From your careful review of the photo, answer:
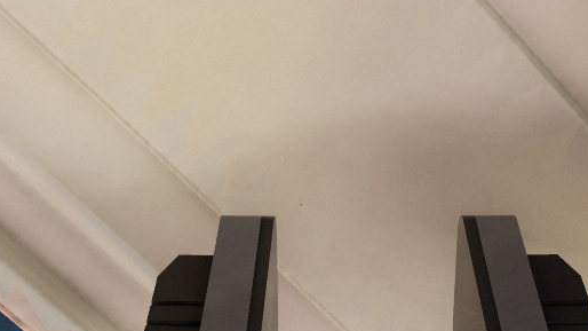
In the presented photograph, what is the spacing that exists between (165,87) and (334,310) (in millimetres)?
46

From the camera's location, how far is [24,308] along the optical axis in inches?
8.77

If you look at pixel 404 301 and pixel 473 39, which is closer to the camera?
pixel 473 39

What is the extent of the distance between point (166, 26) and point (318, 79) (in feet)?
0.076

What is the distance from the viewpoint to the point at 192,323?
15.7cm

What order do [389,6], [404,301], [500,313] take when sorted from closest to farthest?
[500,313], [389,6], [404,301]

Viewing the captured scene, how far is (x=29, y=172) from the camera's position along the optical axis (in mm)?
213

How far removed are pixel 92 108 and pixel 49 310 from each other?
0.036m

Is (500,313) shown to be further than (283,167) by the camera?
No

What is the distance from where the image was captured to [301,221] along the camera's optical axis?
213 mm

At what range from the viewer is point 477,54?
0.656 feet

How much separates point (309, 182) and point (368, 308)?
24 mm

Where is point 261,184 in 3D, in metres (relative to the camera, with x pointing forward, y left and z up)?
(0.210, 0.005, -0.003)

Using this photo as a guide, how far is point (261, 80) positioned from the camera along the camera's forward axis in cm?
20.3

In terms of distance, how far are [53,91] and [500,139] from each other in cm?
6.7

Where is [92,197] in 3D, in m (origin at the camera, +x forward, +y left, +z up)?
(0.214, 0.031, -0.005)

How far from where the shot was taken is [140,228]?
0.216 m

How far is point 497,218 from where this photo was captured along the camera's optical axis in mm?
169

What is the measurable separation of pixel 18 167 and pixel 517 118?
0.076m

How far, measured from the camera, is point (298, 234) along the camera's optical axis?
214 millimetres

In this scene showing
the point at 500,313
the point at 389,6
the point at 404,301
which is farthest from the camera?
the point at 404,301

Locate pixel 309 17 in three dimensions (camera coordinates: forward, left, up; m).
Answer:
(0.198, -0.002, 0.021)
